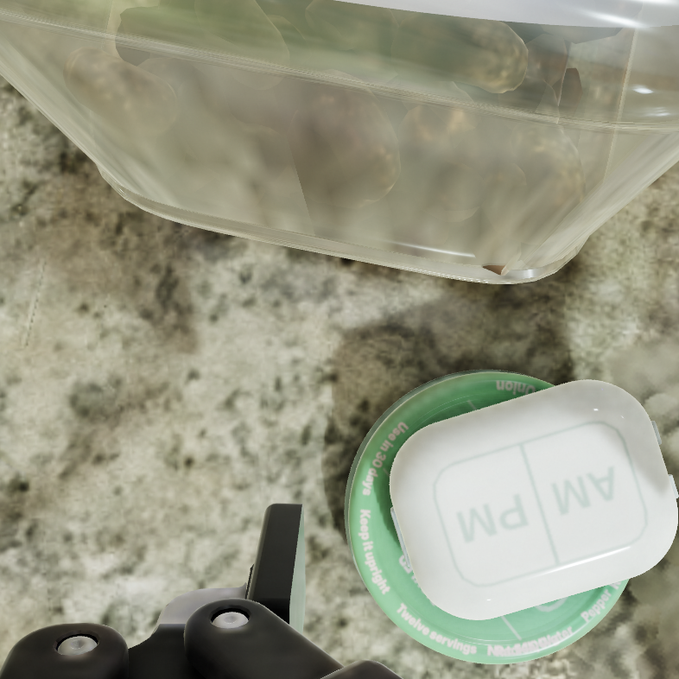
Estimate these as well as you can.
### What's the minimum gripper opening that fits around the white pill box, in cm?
About 5.9 centimetres, judging by the image.

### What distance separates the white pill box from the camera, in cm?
Around 18.0 centimetres.

